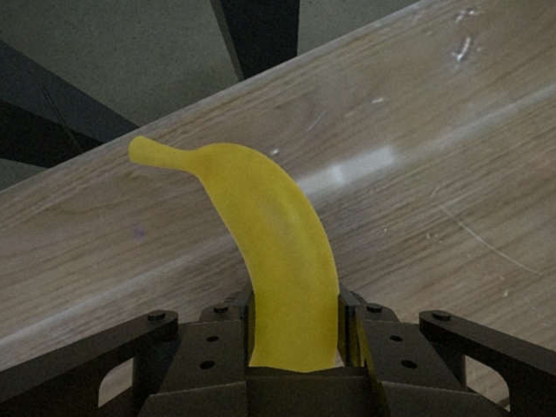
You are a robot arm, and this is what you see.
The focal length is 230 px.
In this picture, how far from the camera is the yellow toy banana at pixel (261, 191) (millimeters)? about 90 millimeters
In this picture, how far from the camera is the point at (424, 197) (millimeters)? about 181 millimeters
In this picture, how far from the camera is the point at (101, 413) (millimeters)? about 62 millimeters
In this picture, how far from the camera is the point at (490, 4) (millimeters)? about 186 millimeters
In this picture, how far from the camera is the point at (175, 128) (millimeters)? about 194 millimeters
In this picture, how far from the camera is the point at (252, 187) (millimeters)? about 91 millimeters
